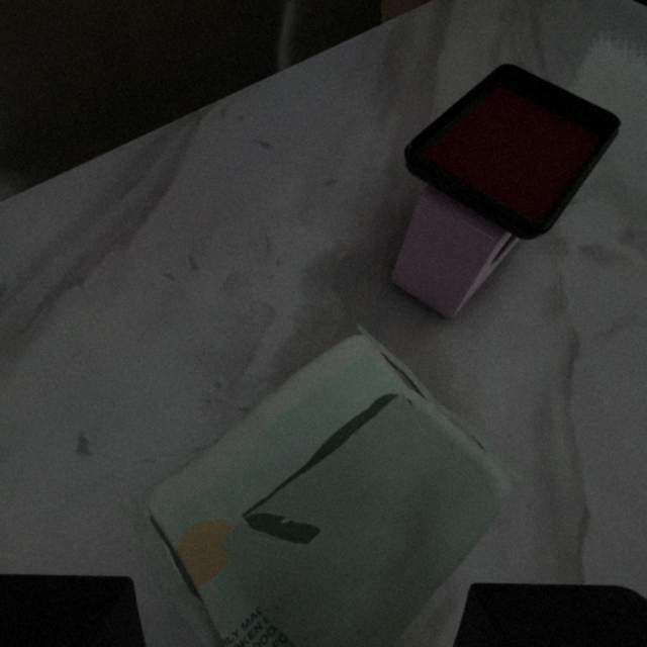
Prompt: What is the distance between the camera and the pink tissue box seen at (451, 251) in cm?
Response: roughly 32.0 centimetres

Prompt: what depth is the point at (417, 565) at
(Unit: cm)
Response: roughly 13.4 centimetres

Prompt: How far back from the lens is the point at (328, 63) in cm?
Response: roughly 61.1 centimetres

